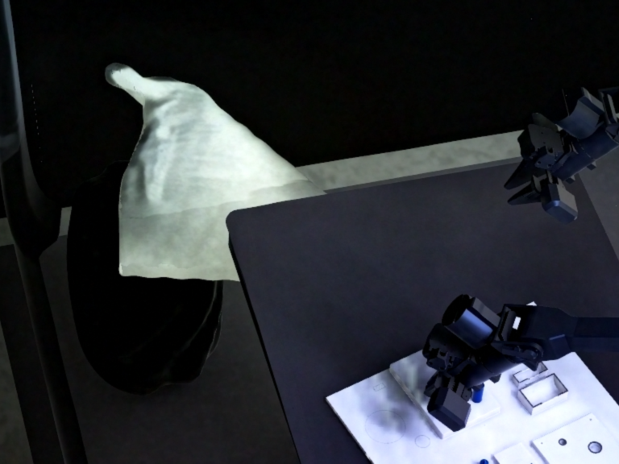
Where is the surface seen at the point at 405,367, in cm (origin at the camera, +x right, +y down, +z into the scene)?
(14.6, 20.8, 367.6)

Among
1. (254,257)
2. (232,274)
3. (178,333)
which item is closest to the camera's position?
(254,257)

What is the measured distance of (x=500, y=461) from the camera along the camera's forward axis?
3.579 m

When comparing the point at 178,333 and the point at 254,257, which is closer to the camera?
the point at 254,257

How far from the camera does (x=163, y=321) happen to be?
171.27 inches

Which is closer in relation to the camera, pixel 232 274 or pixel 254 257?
pixel 254 257

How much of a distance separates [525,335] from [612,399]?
0.314 meters

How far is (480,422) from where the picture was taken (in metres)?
3.634

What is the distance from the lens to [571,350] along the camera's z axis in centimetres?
343.0

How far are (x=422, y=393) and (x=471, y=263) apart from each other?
28.8 centimetres

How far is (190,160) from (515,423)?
889 millimetres

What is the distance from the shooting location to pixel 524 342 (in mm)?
3429

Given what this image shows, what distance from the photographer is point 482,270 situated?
383.2 cm

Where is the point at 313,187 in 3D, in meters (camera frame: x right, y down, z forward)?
(0.006, -0.078, 4.194)

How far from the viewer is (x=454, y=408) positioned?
352.0 centimetres

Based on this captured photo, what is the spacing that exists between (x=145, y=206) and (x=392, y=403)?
2.336 ft

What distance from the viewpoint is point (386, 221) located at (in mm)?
3887

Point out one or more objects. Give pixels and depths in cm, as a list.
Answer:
- white cloth (188, 146): 424.7 cm
